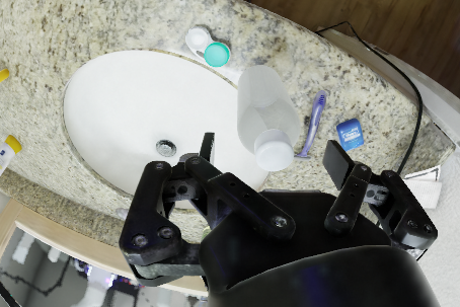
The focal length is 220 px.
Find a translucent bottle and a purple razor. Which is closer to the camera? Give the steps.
Translucent bottle: pixel (263, 89), depth ≈ 19.9 cm
Purple razor: pixel (311, 134), depth ≈ 31.1 cm
Compare the depths: 19.9 < 31.1
Answer: translucent bottle
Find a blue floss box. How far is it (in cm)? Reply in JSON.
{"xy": [346, 136], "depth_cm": 31.6}
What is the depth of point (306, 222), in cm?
8.4
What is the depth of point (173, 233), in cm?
7.3
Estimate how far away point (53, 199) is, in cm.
45.4
